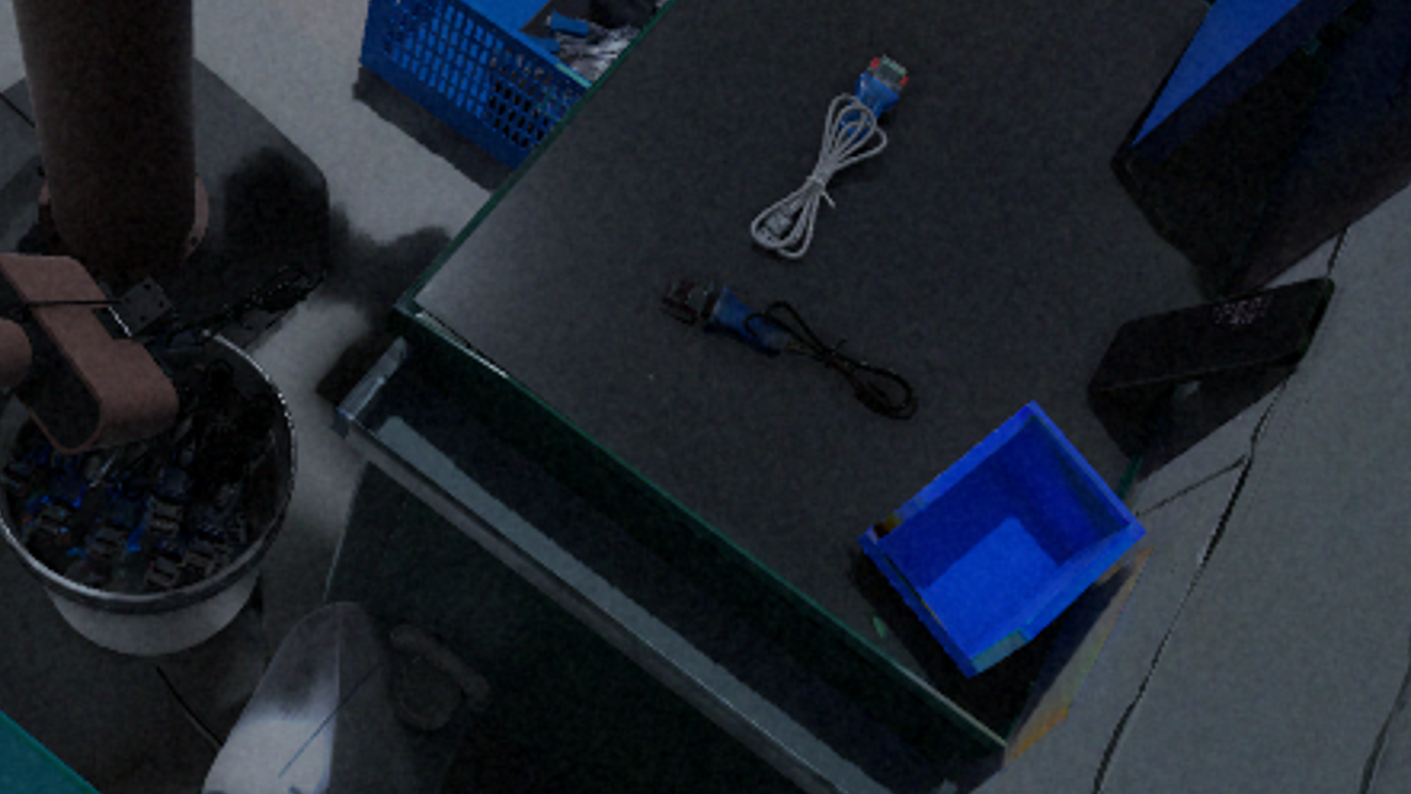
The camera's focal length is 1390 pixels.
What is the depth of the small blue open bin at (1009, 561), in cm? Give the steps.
Real size ≈ 14.8 cm
Edge pixels: (915, 611), (1093, 468)
Size in the image = sqrt((1093 - 915)^2 + (611 - 468)^2) = 228 px
Depth = focal length * real size / size in the image = 1390 * 14.8 / 228 = 90.2 cm
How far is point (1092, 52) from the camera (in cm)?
113.5
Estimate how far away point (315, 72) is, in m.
1.996
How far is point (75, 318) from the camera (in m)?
0.904
